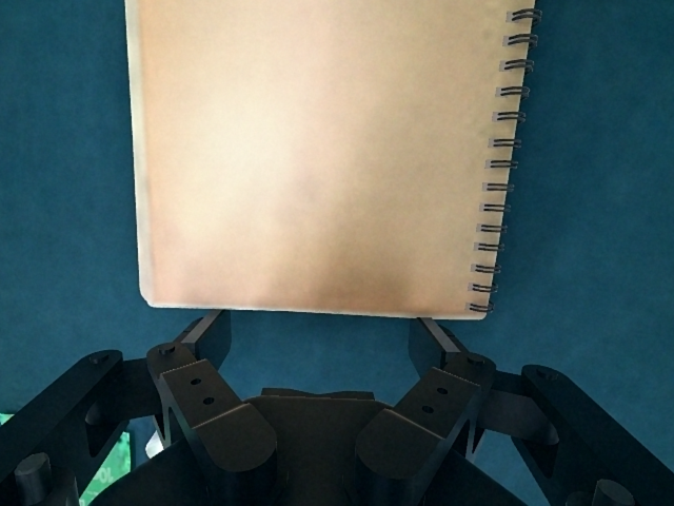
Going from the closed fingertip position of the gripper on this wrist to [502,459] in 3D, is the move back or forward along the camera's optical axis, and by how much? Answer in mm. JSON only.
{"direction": "forward", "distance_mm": 41}

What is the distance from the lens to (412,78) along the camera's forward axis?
11.9 cm

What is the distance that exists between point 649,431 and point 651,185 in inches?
5.46

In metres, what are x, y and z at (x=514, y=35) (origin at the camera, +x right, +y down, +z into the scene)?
(0.065, -0.081, 0.119)

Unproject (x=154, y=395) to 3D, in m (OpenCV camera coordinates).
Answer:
(-0.059, 0.045, 0.092)

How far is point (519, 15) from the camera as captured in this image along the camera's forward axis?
11.8 centimetres

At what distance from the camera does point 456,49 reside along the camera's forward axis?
118 millimetres

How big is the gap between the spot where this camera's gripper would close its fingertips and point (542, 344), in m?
0.122

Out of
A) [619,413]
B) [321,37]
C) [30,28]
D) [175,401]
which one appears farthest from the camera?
[619,413]

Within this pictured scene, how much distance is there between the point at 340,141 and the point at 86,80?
0.132 m

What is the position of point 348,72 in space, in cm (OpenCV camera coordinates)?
(0.3, -6.9, 11.7)

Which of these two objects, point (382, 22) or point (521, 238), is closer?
point (382, 22)

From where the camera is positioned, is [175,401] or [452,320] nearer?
[175,401]

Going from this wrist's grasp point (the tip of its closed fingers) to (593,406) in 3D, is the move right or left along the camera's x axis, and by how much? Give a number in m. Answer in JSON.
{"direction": "right", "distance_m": 0.075}

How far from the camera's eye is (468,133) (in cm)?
12.5

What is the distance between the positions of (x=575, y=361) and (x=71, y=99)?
0.296 meters

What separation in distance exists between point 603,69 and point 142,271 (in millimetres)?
218

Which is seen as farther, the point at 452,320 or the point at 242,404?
the point at 452,320

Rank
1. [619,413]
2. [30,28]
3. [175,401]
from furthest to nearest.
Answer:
[619,413]
[30,28]
[175,401]

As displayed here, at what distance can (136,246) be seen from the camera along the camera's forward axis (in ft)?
0.524

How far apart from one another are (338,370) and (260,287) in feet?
0.261

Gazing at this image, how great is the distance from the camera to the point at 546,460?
9.1 cm

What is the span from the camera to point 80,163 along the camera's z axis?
0.149 metres

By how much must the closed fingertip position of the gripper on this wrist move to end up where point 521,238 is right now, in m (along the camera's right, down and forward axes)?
(0.100, -0.042, 0.009)

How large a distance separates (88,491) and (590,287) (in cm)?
33.1

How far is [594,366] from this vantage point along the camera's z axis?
7.00 inches

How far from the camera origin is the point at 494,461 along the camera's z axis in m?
0.193
